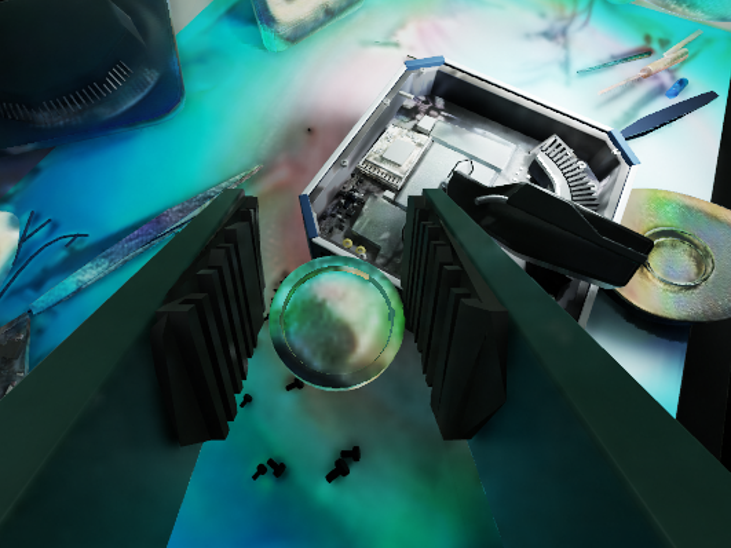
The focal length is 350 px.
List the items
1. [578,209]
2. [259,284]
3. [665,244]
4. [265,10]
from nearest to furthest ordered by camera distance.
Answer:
[259,284]
[578,209]
[665,244]
[265,10]

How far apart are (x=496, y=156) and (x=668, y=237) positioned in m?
0.106

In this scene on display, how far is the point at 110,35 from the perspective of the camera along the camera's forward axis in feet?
0.687

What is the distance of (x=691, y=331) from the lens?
37.3cm

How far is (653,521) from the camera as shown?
0.072 ft

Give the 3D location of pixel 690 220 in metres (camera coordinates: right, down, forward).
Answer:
(0.179, -0.029, 0.202)

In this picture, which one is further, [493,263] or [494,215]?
[494,215]

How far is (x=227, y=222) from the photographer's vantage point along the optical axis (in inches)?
2.33

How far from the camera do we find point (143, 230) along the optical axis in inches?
7.06

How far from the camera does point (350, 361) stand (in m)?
0.082

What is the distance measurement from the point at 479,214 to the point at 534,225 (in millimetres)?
19

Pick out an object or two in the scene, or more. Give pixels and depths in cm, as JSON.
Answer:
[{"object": "long thin strip", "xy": [117, 260], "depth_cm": 17.4}, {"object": "small round container", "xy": [362, 328], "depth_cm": 8.5}]

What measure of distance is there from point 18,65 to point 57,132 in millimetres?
43

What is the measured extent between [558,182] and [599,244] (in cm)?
6.6

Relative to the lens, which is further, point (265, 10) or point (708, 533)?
point (265, 10)

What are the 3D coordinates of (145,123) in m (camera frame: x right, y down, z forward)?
(-0.133, -0.091, 0.208)

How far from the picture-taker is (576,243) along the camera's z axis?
12.0 cm

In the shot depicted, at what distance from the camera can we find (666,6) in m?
0.111
